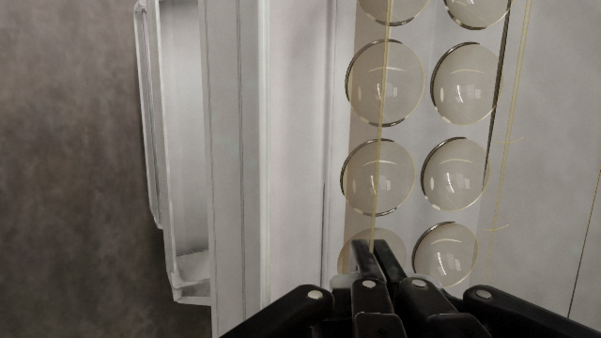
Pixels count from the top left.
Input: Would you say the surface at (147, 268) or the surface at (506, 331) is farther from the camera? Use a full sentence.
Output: Comparing the surface at (506, 331) and the surface at (147, 268), the more distant object is the surface at (147, 268).
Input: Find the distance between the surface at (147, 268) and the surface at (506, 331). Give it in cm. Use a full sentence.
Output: The distance separating the surface at (147, 268) and the surface at (506, 331) is roughly 112.6 cm.
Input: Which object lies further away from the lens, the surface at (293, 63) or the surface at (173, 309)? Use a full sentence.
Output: Comparing how far the surface at (293, 63) and the surface at (173, 309) are from the camera, the farther is the surface at (173, 309).
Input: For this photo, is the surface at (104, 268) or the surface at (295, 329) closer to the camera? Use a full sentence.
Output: Out of the surface at (104, 268) and the surface at (295, 329), closest to the camera is the surface at (295, 329).
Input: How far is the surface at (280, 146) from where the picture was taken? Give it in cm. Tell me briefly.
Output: The surface at (280, 146) sits 23.5 cm from the camera.
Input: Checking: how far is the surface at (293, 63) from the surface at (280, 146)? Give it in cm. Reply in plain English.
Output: Straight-line distance, the surface at (293, 63) to the surface at (280, 146): 5.1 cm.
